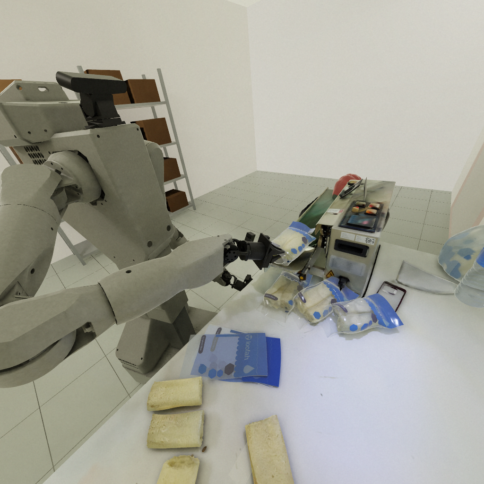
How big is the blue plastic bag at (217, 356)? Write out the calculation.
True size ≈ 25.9 cm
Opposite edges: (184, 357), (267, 355)
Apparent size = √((267 − 184)² + (357 − 355)²) = 83 px
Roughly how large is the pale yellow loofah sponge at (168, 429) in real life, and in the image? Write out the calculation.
True size ≈ 12.5 cm
Opposite edges: (148, 430), (203, 428)
Apparent size = √((203 − 148)² + (430 − 428)²) = 55 px
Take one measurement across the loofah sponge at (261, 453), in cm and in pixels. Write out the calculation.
True size ≈ 8.0 cm
Opposite edges: (249, 457), (285, 448)
Apparent size = √((285 − 249)² + (457 − 448)²) = 37 px
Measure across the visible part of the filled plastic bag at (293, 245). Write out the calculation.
True size ≈ 11.2 cm
Opposite edges: (282, 232), (301, 253)
Apparent size = √((301 − 282)² + (253 − 232)²) = 28 px
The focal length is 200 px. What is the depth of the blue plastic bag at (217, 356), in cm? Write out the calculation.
Depth = focal length × true size ÷ apparent size = 200 × 25.9 ÷ 83 = 62.4 cm
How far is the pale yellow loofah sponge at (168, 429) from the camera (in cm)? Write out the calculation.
Depth = focal length × true size ÷ apparent size = 200 × 12.5 ÷ 55 = 45.5 cm
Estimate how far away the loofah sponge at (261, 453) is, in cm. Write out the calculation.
Depth = focal length × true size ÷ apparent size = 200 × 8.0 ÷ 37 = 43.2 cm
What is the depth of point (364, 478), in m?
0.409
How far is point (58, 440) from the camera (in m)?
1.147
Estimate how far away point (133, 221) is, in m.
0.687
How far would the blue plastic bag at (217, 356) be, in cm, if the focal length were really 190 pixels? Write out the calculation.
Depth = focal length × true size ÷ apparent size = 190 × 25.9 ÷ 83 = 59.3 cm
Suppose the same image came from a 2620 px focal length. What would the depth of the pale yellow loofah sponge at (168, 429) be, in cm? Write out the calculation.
Depth = focal length × true size ÷ apparent size = 2620 × 12.5 ÷ 55 = 595.5 cm
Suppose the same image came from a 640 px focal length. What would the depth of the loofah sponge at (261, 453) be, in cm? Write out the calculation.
Depth = focal length × true size ÷ apparent size = 640 × 8.0 ÷ 37 = 138.4 cm
